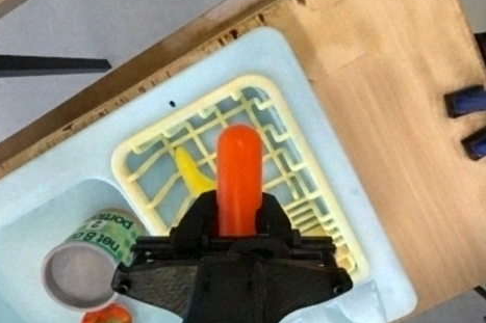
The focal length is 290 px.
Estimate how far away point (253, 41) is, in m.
0.190
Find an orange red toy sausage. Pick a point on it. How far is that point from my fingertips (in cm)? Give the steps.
Where the fingertips would meet: pixel (239, 206), depth ≈ 18.5 cm
Orange red toy sausage: pixel (244, 143), depth ≈ 15.0 cm
Forward = object depth − fingertip depth = 15.0 − 18.5 = -3.5 cm
Right of the fingertips ≈ 0.4 cm
Down from the fingertips ≈ -4.3 cm
Distance = √(forward² + right² + down²) = √((-3.5)² + 0.4² + (-4.3)²) = 5.6 cm
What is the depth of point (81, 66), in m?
0.828
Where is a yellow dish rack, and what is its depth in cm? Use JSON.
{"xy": [121, 160], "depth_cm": 19.9}
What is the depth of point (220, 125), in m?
0.256
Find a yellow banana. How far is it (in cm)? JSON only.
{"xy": [202, 184], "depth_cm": 23.3}
